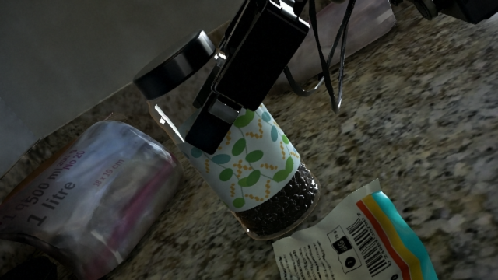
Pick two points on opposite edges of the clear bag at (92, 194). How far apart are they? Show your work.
Actual size ≈ 16.1 cm
Edges: (45, 253), (142, 132)
Size in pixels = sqrt((142 - 45)^2 + (253 - 132)^2) = 155 px
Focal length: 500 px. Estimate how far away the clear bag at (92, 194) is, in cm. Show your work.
Distance = focal length * actual size / size in pixels = 500 * 16.1 / 155 = 51.9 cm
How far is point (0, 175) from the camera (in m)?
0.707
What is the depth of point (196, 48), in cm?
31.9
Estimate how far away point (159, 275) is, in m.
0.430
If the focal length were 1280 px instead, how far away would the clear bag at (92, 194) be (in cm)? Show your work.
Distance = focal length * actual size / size in pixels = 1280 * 16.1 / 155 = 133.0 cm
